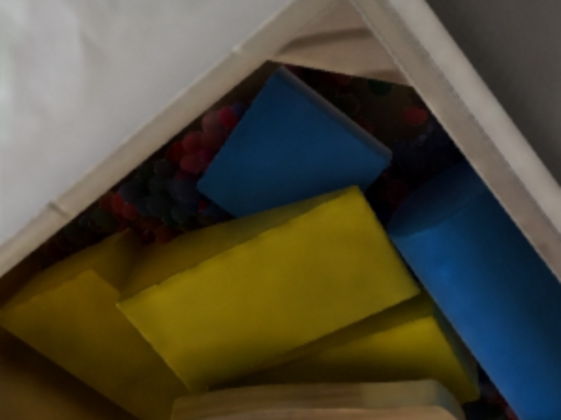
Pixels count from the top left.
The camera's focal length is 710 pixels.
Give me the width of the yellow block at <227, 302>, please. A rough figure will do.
roughly 3cm
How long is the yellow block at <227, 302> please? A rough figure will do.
roughly 6cm
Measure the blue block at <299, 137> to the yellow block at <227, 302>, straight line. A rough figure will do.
roughly 4cm
